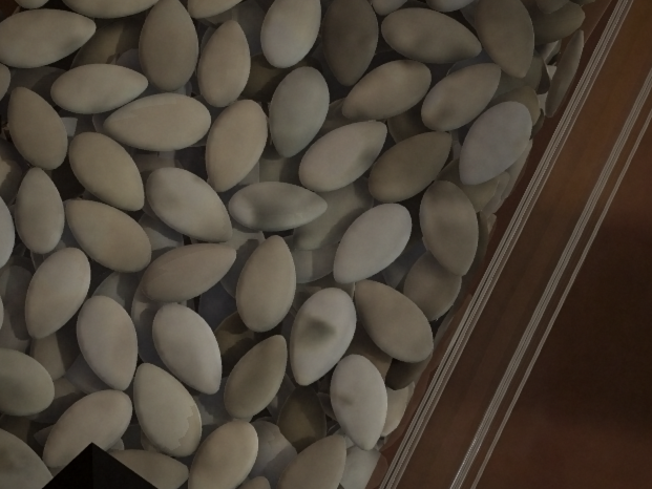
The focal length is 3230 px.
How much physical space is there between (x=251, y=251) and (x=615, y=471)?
0.084 m

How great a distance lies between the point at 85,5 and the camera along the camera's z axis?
599mm

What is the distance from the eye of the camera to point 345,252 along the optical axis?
581 mm

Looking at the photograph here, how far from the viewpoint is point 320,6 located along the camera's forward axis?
60.1 cm

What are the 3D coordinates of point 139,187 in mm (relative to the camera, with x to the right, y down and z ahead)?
(-34, -10, 586)

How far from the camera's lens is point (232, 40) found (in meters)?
0.596

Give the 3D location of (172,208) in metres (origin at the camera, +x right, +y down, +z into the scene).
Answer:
(-0.028, -0.007, 0.584)

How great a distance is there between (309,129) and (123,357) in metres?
0.055

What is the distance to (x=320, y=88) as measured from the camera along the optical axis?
1.946 feet

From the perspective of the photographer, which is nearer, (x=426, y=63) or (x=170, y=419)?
(x=170, y=419)

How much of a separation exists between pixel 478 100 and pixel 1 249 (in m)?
0.091

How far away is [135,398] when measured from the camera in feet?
1.871

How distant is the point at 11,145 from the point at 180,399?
61 mm

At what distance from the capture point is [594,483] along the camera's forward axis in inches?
24.01

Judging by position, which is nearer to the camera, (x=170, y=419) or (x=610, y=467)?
(x=170, y=419)

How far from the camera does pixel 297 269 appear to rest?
58.4cm
